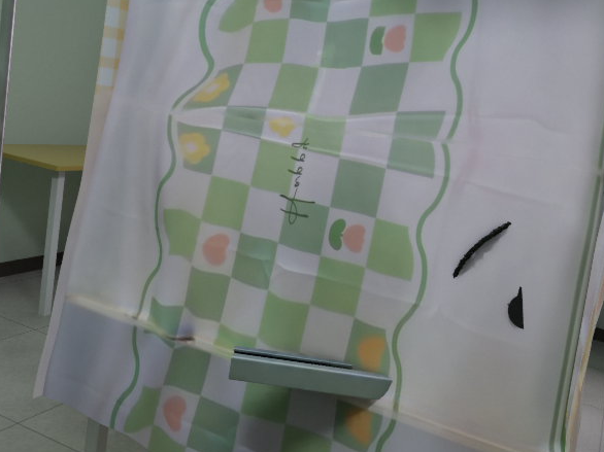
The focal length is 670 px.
<question>Tell me the distance from the viewpoint to the metal rail @ (298, 377). Reply in plain English.</question>
<answer>The estimated depth of the metal rail @ (298, 377) from the camera is 1.14 m.</answer>
<question>Find the depth of point (132, 446). Reply in plain English.</question>
<answer>Point (132, 446) has a depth from the camera of 2.28 m.</answer>
<question>Which is closer to where the photo was taken from, point (8, 68) or point (459, 263)? Reply in plain English.</question>
<answer>Depth-wise, of point (8, 68) and point (459, 263), the nearer is point (459, 263).</answer>
<question>distance the metal rail @ (298, 377) and point (247, 364)
Reply in plain English.</question>
<answer>Measured in 3D, the distance from the metal rail @ (298, 377) to point (247, 364) is 0.09 m.</answer>
<question>Estimate the camera's range to point (9, 42). Reply in plain English.</question>
<answer>Seen from the camera, point (9, 42) lies at a depth of 1.30 m.</answer>
<question>Quick one: point (42, 409) nearer the lens than point (247, 364)?</question>
<answer>No</answer>
